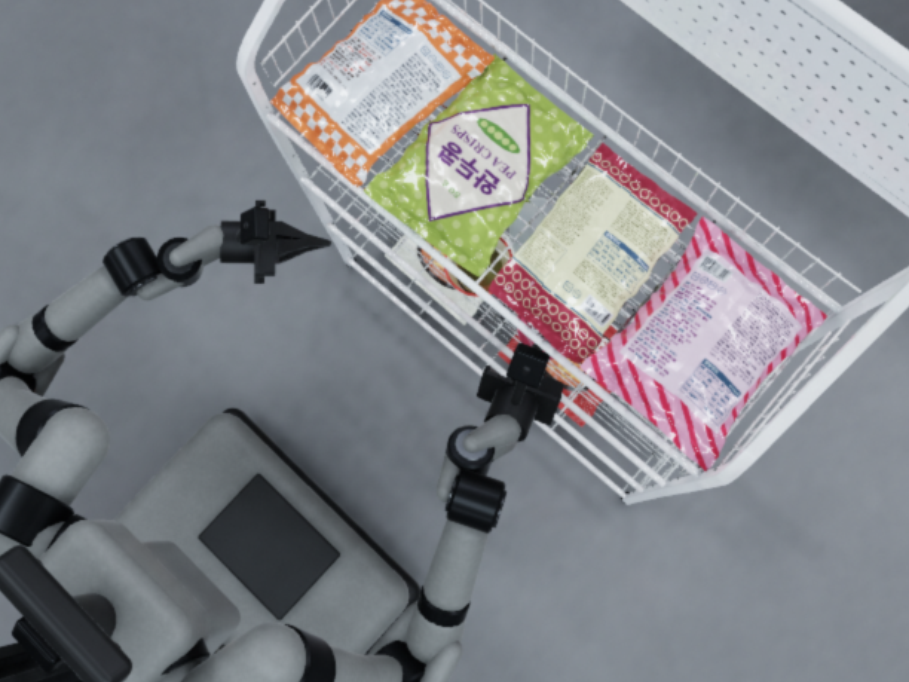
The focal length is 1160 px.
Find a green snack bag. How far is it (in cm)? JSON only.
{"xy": [446, 204], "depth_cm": 136.0}
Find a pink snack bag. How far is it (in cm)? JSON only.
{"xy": [731, 341], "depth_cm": 126.5}
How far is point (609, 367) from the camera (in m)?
1.292
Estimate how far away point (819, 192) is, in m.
2.223
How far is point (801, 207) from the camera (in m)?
2.220
